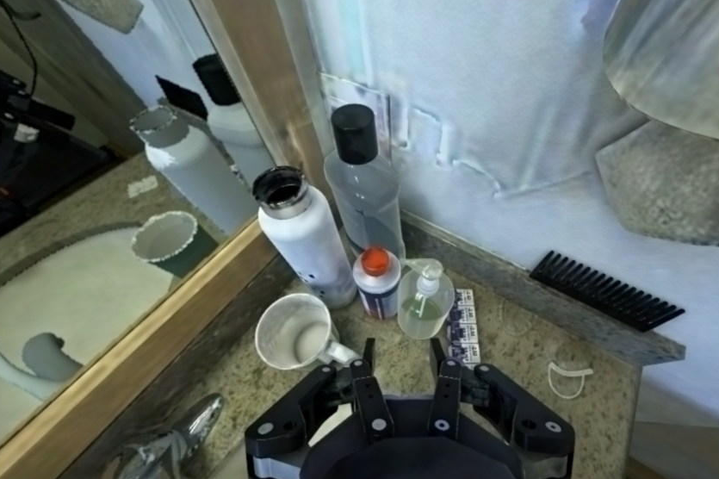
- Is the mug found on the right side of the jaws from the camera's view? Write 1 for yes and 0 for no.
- 0
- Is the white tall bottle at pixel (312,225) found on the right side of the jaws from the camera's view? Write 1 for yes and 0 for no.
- 0
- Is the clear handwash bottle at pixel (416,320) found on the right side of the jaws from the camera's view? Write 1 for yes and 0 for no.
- 1
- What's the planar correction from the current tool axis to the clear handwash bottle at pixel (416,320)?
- right: 2.0 cm, down: 1.7 cm
